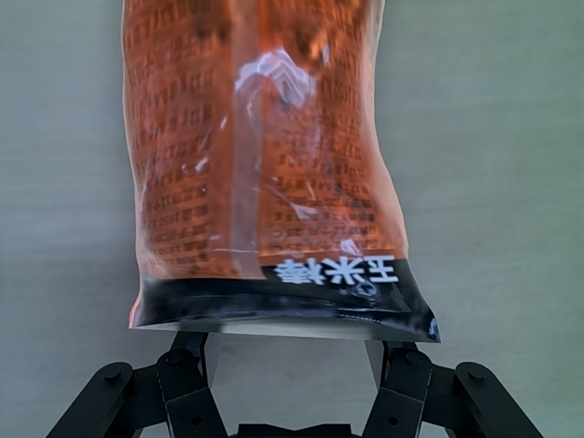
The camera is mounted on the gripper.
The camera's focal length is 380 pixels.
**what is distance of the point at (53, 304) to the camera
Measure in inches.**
8

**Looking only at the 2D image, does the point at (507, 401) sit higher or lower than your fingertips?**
lower

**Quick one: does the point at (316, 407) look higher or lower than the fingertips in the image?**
lower

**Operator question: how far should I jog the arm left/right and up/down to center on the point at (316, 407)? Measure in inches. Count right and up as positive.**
[+1, -3]

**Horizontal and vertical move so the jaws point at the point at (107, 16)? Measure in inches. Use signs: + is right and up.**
[-3, +5]

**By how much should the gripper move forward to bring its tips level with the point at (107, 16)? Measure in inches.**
1

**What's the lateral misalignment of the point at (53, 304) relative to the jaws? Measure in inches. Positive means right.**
-5

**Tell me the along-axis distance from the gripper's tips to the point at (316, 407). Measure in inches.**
1

